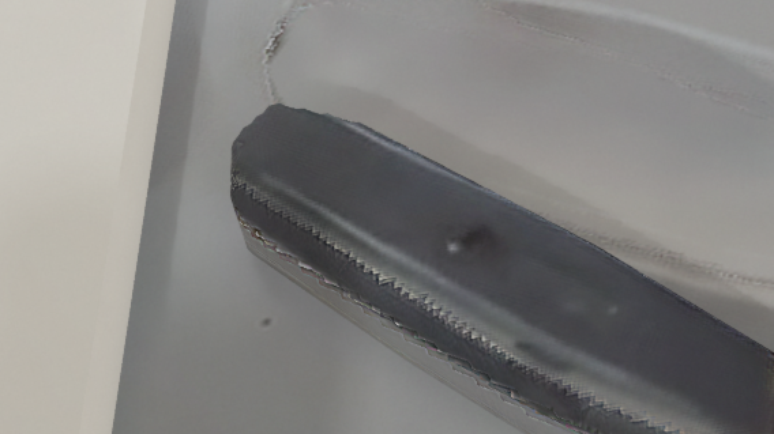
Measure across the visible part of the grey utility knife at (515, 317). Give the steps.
Actual span: about 3.5 cm
Endpoints: (467, 398), (568, 230)
Span in pixels = sqrt((568 - 467)^2 + (398 - 230)^2) = 196 px
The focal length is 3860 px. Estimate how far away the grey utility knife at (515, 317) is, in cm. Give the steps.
Depth = focal length * actual span / span in pixels = 3860 * 3.5 / 196 = 68.9 cm
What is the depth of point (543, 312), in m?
0.682
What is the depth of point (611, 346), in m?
0.673
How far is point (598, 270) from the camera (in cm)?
68.7
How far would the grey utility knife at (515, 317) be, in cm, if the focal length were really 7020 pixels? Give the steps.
Depth = focal length * actual span / span in pixels = 7020 * 3.5 / 196 = 125.4 cm
